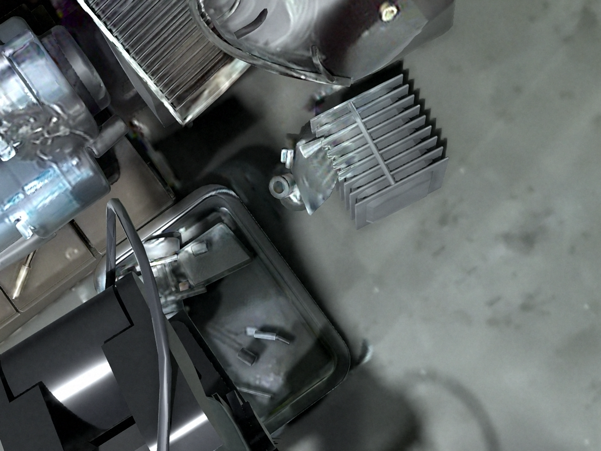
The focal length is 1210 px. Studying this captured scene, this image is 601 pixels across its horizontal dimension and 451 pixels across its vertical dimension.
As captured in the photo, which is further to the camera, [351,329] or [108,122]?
[351,329]

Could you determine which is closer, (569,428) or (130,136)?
(569,428)

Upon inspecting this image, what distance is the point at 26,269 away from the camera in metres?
1.255

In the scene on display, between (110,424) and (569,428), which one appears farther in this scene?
(569,428)

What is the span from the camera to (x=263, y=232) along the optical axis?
131.8 cm

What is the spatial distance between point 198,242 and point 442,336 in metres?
0.286

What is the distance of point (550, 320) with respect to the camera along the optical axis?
132.2cm

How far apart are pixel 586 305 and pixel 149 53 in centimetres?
54.5

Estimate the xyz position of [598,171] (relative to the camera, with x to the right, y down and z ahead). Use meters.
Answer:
(0.334, -0.061, 1.352)

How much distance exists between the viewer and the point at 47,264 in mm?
1265

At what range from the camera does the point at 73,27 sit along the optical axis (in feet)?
4.665

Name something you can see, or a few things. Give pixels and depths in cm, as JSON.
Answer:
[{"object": "finned cylinder barrel", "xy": [389, 142], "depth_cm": 124.9}]

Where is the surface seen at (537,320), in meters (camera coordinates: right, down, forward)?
(0.259, 0.104, 1.323)

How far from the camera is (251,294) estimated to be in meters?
1.344

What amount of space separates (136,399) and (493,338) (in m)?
0.822

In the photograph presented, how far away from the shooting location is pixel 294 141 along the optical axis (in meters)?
1.379

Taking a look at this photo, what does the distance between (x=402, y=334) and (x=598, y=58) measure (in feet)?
1.273

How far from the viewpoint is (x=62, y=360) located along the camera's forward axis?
588mm
